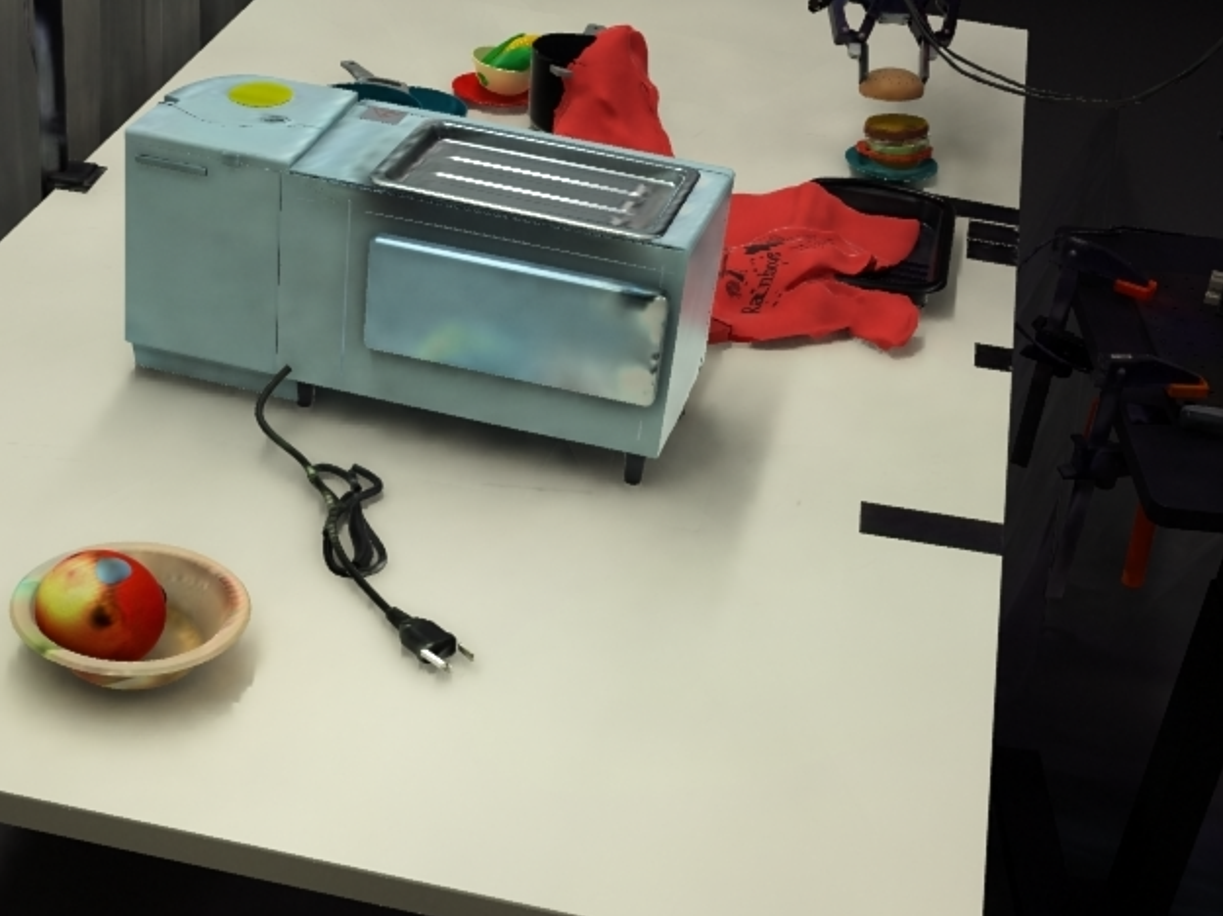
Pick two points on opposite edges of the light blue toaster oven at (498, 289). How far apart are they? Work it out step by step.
True size ≈ 46.6 cm
Edge pixels: (125, 213), (708, 332)
Size in pixels = √((708 − 125)² + (332 − 213)²) = 595 px
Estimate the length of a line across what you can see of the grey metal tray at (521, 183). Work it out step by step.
True size ≈ 22.9 cm
Edge pixels: (393, 149), (682, 205)
Size in pixels = √((682 − 393)² + (205 − 149)²) = 294 px
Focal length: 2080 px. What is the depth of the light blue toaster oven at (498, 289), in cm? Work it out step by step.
Depth = focal length × true size ÷ size in pixels = 2080 × 46.6 ÷ 595 = 162.9 cm
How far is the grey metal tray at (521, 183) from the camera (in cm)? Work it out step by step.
Depth = focal length × true size ÷ size in pixels = 2080 × 22.9 ÷ 294 = 162.0 cm
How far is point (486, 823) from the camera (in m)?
1.295
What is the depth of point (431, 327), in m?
1.597
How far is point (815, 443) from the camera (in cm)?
172.6
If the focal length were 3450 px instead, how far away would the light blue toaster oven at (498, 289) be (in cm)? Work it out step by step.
Depth = focal length × true size ÷ size in pixels = 3450 × 46.6 ÷ 595 = 270.2 cm
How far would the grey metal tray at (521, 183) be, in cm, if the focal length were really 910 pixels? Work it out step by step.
Depth = focal length × true size ÷ size in pixels = 910 × 22.9 ÷ 294 = 70.9 cm
